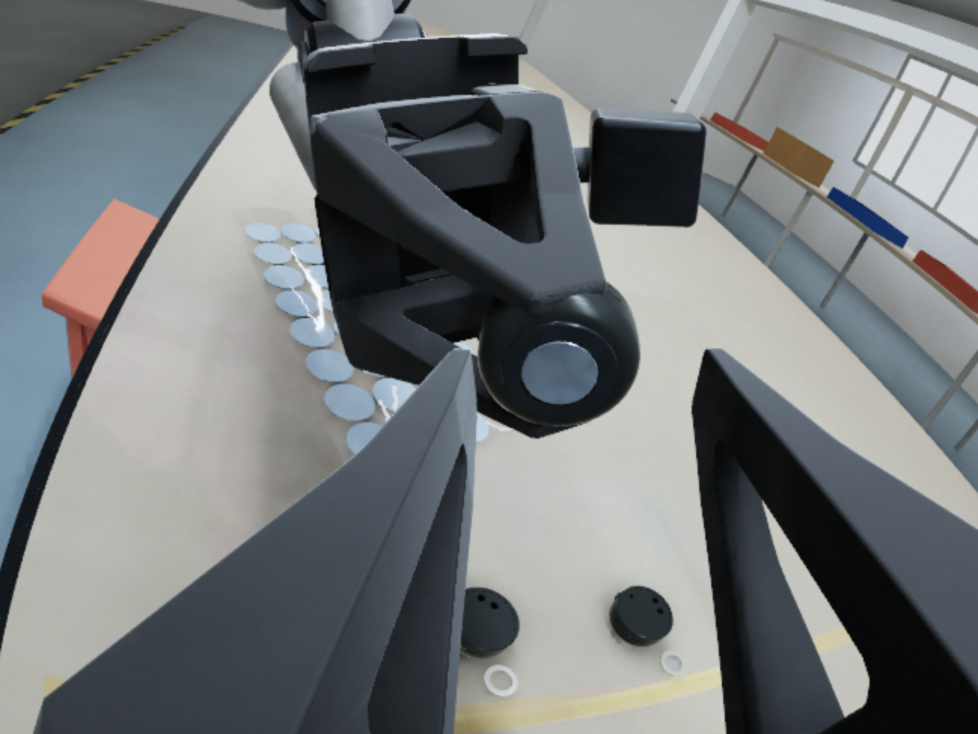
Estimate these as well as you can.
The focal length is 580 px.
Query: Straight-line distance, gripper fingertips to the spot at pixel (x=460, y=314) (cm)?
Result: 7.2
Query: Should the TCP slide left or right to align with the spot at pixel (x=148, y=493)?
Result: left
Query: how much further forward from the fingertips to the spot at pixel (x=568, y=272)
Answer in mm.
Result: 14
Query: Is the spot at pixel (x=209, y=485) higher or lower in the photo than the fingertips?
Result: lower
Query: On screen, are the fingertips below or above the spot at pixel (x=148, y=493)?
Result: above
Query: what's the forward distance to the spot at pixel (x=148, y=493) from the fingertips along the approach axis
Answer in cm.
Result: 3.8
